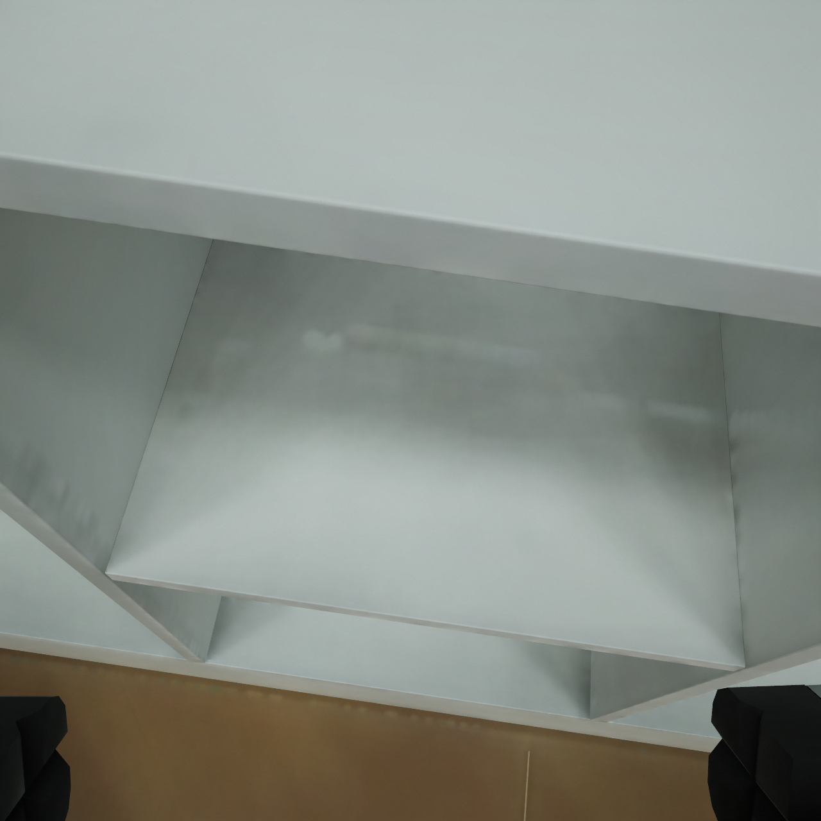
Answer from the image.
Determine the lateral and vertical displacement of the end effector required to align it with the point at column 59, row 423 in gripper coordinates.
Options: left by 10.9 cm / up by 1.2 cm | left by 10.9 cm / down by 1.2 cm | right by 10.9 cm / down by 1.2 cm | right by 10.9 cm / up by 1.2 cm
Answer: left by 10.9 cm / up by 1.2 cm
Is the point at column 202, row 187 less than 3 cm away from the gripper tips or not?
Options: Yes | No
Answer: No
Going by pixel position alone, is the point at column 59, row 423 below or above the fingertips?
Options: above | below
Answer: above
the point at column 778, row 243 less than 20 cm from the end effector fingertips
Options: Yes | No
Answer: Yes
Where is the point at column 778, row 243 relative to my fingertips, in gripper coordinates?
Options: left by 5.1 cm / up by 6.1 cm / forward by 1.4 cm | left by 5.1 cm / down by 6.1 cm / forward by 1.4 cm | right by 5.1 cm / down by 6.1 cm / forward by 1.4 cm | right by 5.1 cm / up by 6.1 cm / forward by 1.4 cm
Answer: right by 5.1 cm / up by 6.1 cm / forward by 1.4 cm
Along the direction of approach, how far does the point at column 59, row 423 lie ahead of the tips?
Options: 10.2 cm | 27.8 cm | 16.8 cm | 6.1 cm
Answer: 16.8 cm
